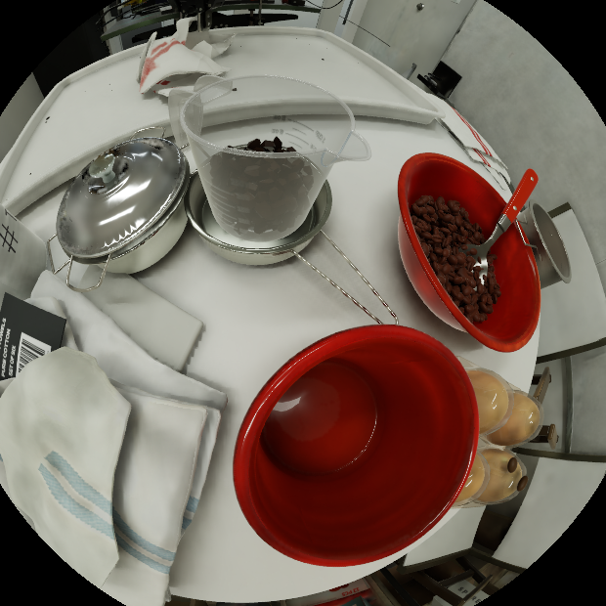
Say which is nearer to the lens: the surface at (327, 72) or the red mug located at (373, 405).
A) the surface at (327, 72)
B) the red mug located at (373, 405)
B
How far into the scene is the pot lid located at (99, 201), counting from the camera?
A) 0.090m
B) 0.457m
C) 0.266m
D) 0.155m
A
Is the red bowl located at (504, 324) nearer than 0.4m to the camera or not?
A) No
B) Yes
B
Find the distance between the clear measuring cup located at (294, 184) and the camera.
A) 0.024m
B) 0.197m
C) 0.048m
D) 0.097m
D
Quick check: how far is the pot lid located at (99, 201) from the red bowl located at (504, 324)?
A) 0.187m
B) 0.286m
B
